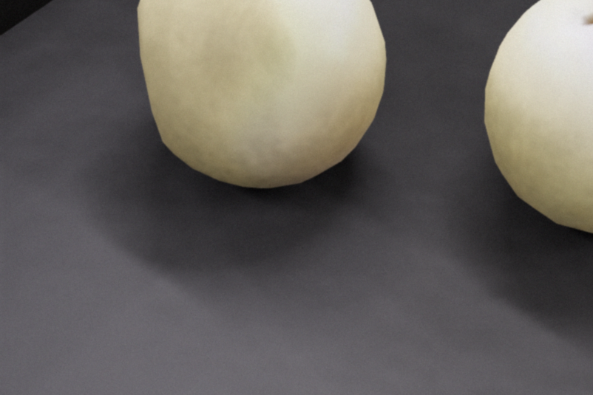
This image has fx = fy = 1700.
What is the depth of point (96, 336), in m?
0.533
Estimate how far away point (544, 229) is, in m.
0.573
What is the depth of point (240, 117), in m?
0.526
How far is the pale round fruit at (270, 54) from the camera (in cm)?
54.3
